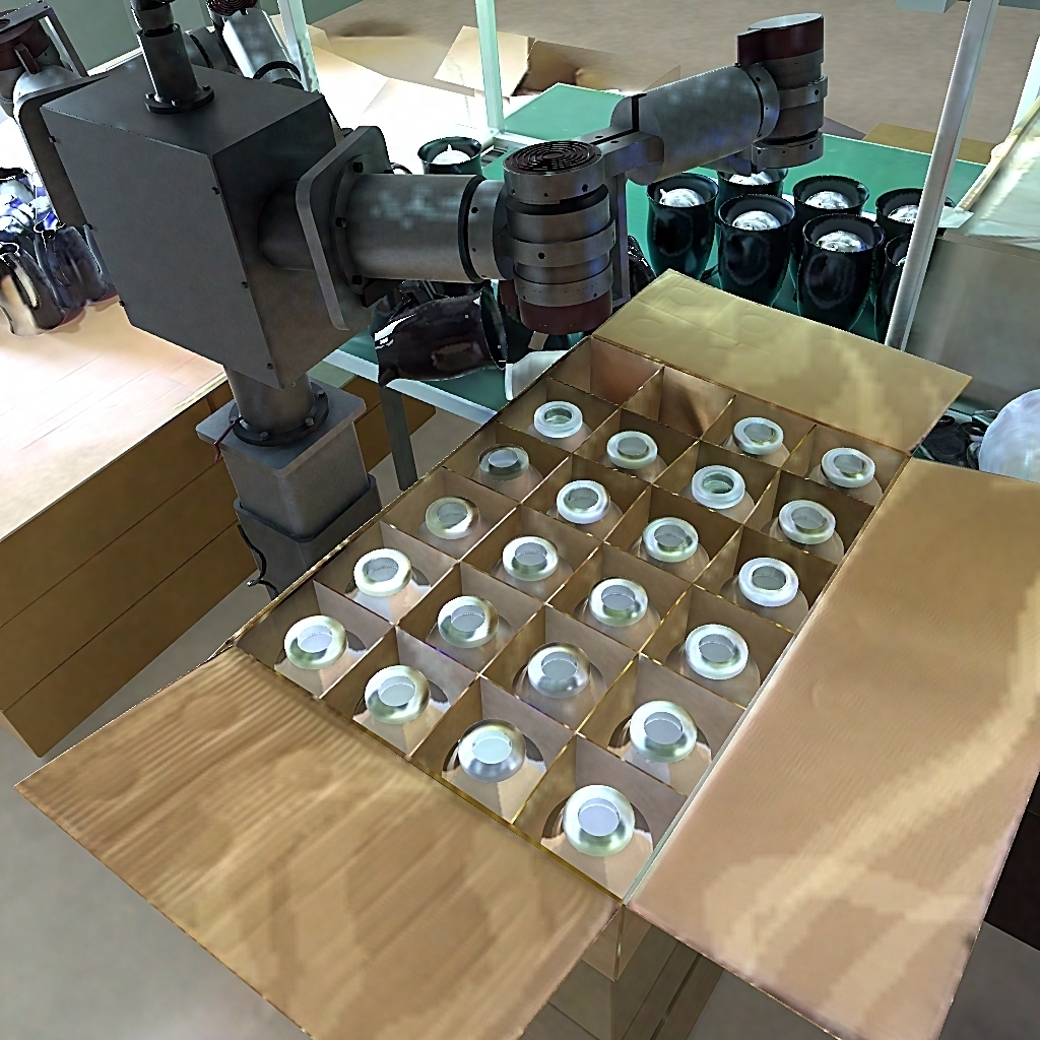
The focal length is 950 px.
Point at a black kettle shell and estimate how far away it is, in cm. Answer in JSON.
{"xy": [457, 351], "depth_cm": 144.6}
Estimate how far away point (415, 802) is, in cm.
76.9
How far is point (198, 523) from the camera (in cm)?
217.0
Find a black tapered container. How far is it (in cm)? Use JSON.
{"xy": [748, 262], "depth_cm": 162.9}
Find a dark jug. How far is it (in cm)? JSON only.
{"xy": [27, 279], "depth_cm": 214.1}
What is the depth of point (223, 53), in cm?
138.6
